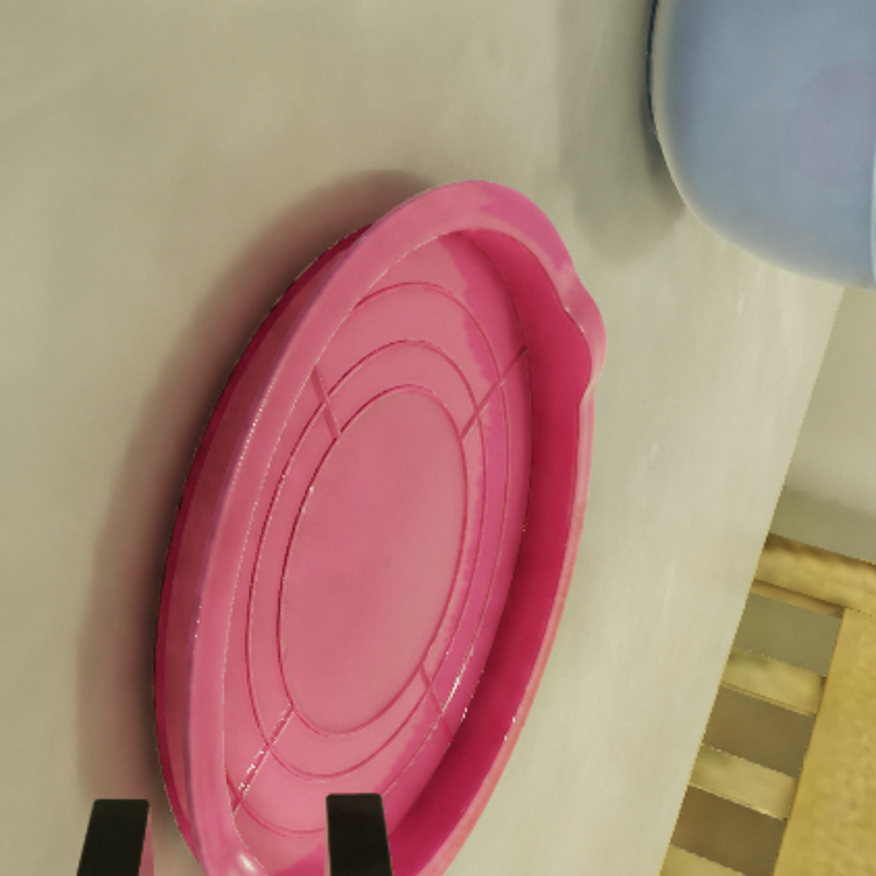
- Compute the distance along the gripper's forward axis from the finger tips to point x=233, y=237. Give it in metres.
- 0.079 metres
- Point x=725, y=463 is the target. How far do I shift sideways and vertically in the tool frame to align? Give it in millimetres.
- 215 millimetres right / 87 millimetres down
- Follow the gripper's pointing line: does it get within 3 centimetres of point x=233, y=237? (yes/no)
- No
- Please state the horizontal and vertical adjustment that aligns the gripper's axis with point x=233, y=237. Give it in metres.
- 0.004 metres left / 0.067 metres up
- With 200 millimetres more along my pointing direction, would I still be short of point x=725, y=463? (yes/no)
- Yes
